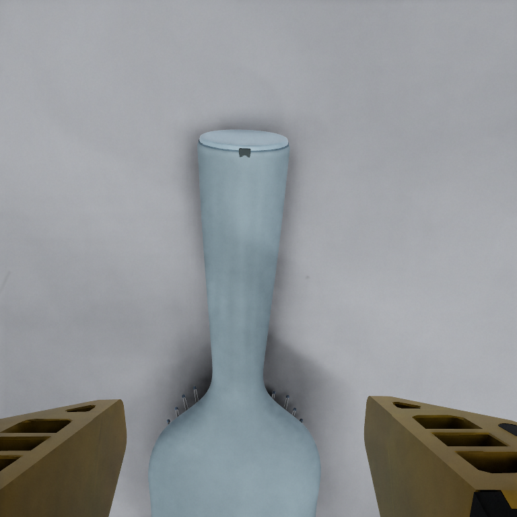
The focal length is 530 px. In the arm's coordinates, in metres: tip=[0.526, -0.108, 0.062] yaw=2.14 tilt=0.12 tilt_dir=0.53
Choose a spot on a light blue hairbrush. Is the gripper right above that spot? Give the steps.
Light blue hairbrush: pixel (204, 450)
Spot straight below the gripper: (250, 313)
Gap right in the image ≈ -0.017 m
Gap up in the image ≈ -0.059 m
Image right, in the arm's axes = (cos(yaw), sin(yaw)) = (cos(2.14), sin(2.14)) = (-0.539, 0.842)
Image up, in the arm's axes = (-sin(yaw), cos(yaw)) = (-0.842, -0.539)
Move = gap right × image right + gap up × image up = -0.017 × (-0.539, 0.842) + (-0.059) × (-0.842, -0.539) = (0.059, 0.017) m
New position = tip + move = (0.526, -0.108) + (0.059, 0.017) = (0.585, -0.091) m
Length of the move = √(0.059² + 0.017²) = 0.061 m
Lined up (within 0.02 m)? 0.061 ≥ 0.02, so no
